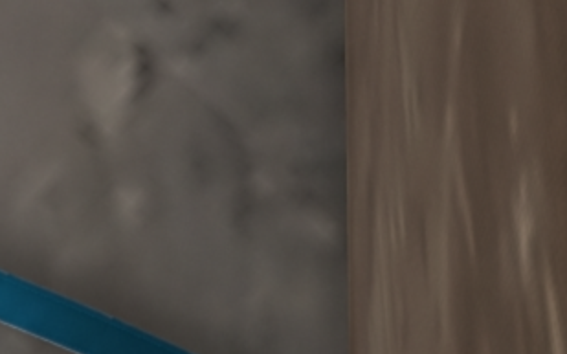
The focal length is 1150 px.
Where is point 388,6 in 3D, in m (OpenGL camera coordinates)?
(0.019, 0.032, -0.215)

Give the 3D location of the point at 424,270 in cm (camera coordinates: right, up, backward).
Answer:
(2.3, -1.5, -18.7)

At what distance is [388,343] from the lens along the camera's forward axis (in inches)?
8.37

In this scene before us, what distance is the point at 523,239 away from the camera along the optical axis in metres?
0.141

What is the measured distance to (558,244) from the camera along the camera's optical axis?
12.9 cm

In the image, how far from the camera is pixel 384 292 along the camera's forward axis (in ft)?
0.708

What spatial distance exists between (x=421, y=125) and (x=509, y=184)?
0.045 metres

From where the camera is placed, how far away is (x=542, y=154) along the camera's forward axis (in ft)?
0.442

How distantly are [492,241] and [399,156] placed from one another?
0.179 ft

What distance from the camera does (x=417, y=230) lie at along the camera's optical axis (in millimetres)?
192

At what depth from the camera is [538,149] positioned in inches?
5.35

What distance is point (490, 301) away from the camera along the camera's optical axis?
0.153 m

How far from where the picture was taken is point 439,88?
179 millimetres

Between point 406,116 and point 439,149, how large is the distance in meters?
0.022

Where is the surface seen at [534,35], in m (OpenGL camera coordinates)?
(0.030, 0.017, -0.138)
